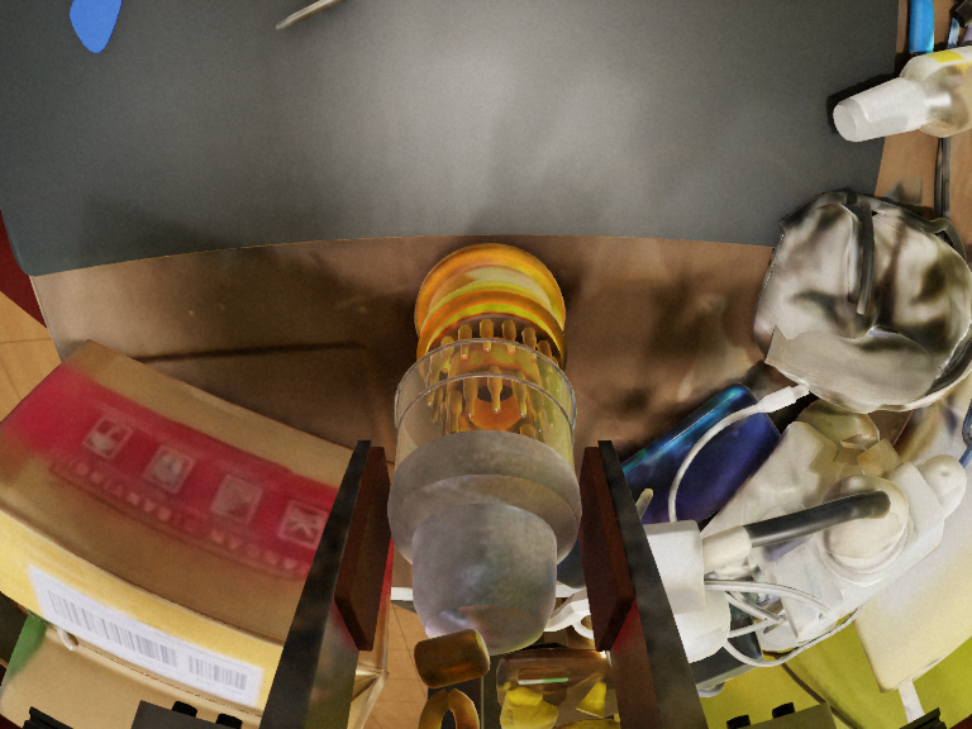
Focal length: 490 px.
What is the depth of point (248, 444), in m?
0.20
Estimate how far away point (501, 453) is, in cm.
9.6
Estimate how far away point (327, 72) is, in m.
0.14
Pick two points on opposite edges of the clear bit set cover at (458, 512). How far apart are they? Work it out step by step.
Actual size ≈ 4.2 cm
Edge pixels: (387, 516), (581, 506)
Size in pixels = √((581 − 387)² + (516 − 506)²) = 194 px
